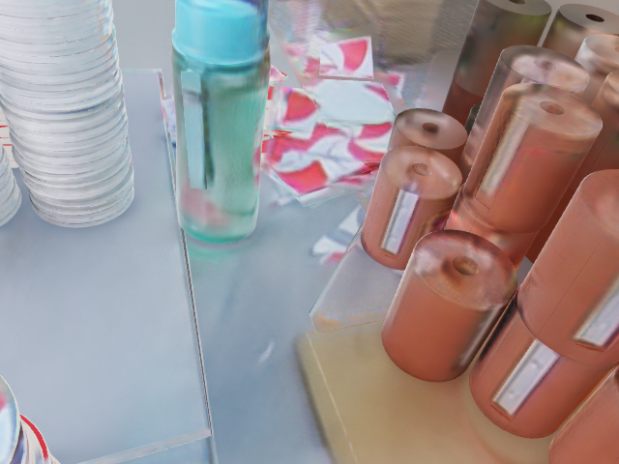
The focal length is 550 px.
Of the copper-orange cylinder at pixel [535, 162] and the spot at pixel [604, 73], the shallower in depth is the copper-orange cylinder at pixel [535, 162].
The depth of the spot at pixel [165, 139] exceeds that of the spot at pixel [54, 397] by 25 cm.
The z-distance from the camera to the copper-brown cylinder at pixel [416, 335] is 42 cm.
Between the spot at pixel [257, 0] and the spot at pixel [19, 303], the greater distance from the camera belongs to the spot at pixel [19, 303].
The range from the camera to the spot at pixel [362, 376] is 45 cm.
